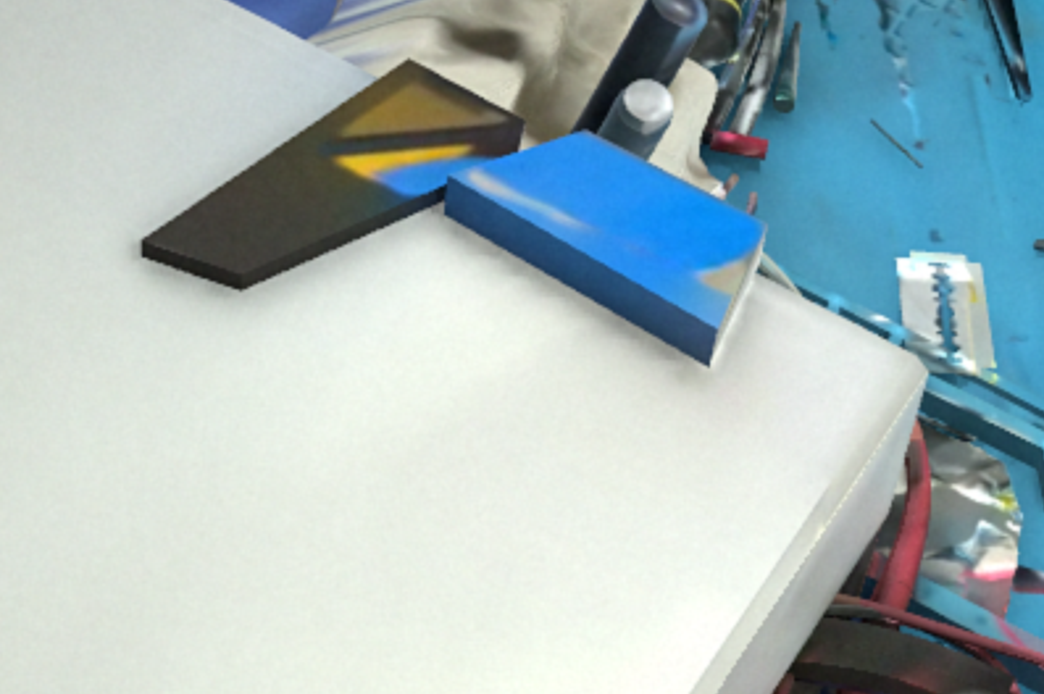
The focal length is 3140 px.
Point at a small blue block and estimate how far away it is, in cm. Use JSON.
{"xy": [566, 216], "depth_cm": 66.8}
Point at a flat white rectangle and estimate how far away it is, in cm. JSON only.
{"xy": [919, 279], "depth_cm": 81.9}
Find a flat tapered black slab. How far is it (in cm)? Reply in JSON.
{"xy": [251, 237], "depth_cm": 67.2}
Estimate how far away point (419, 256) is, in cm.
67.7
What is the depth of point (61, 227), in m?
0.681
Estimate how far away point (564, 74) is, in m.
0.811
